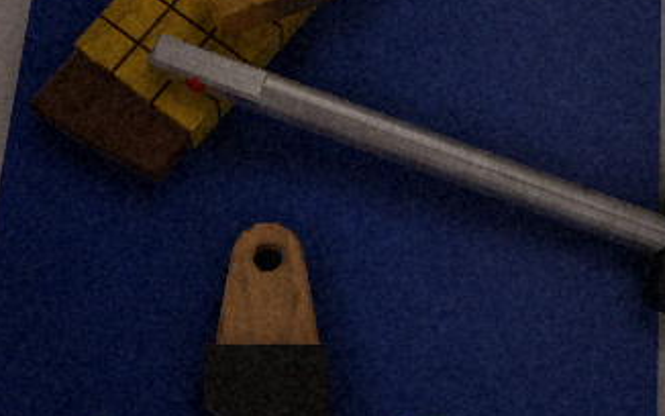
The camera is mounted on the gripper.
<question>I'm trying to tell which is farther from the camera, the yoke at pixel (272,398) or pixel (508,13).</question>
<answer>My answer is pixel (508,13).</answer>
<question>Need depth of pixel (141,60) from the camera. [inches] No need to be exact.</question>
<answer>It's 10 in away.</answer>
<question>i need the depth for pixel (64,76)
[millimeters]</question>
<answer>I'd estimate 242 mm.</answer>
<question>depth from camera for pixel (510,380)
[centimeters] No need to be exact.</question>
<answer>I'd say 24 cm.</answer>
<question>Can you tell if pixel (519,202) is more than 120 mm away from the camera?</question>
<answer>Yep</answer>
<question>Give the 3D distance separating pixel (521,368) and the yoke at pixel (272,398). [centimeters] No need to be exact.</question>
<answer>Approximately 5 cm.</answer>
